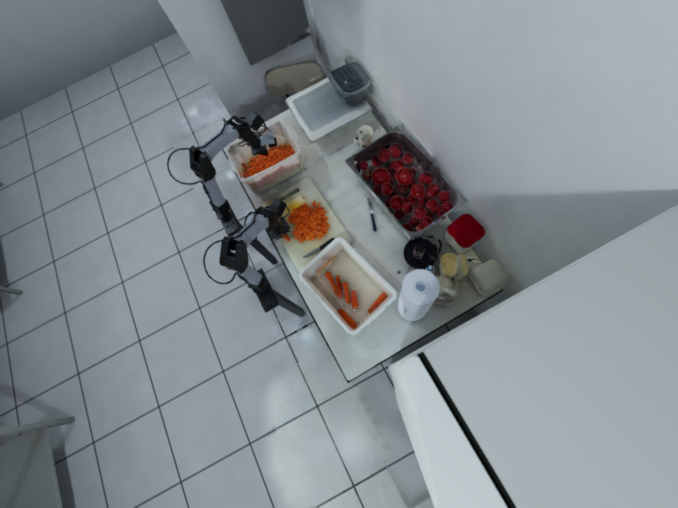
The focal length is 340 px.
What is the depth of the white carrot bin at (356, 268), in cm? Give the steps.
Actual span ~ 39.9 cm
Edge pixels: (318, 254), (376, 317)
Span in pixels = sqrt((376 - 318)**2 + (317 - 254)**2) = 86 px
Depth = focal length * actual span / span in pixels = 340 * 39.9 / 86 = 157.7 cm
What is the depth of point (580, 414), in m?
0.56
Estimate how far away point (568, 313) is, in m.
0.61
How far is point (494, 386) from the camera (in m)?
0.59
